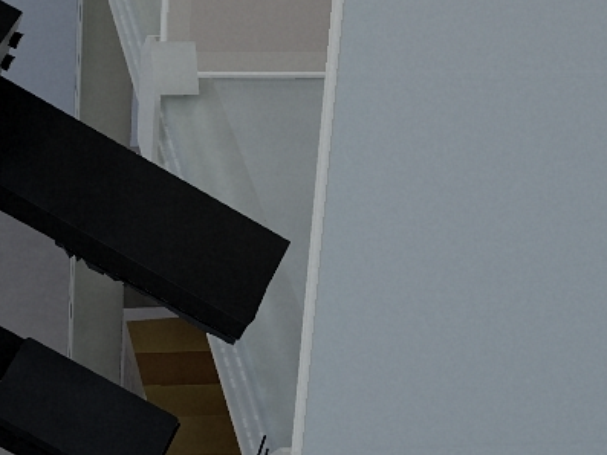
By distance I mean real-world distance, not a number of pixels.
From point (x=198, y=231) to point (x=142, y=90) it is 0.658 m.
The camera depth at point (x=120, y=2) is 1.266 m.
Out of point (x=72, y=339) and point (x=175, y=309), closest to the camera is point (x=175, y=309).
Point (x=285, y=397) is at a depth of 0.828 m.
